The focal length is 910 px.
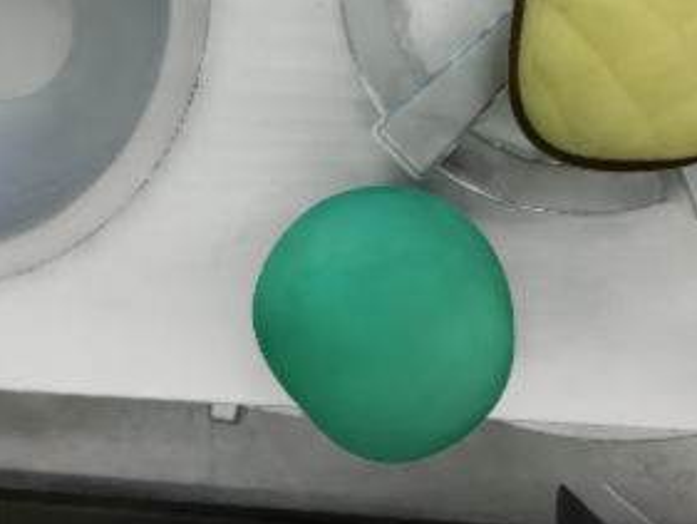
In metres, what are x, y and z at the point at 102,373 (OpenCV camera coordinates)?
(-0.070, 0.032, 0.258)

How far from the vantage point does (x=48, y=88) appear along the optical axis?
0.308 m

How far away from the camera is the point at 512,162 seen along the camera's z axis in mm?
238

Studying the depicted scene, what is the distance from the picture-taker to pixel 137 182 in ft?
0.816

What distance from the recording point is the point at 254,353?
25.7 cm

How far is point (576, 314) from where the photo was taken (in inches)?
10.05

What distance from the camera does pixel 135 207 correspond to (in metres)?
0.253

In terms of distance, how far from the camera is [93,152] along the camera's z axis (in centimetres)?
28.5

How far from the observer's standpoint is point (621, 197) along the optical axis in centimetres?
23.9

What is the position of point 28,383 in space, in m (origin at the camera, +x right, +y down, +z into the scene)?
(-0.092, 0.035, 0.259)

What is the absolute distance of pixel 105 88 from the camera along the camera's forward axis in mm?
298

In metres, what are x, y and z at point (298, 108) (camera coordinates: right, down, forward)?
(-0.014, -0.043, 0.249)
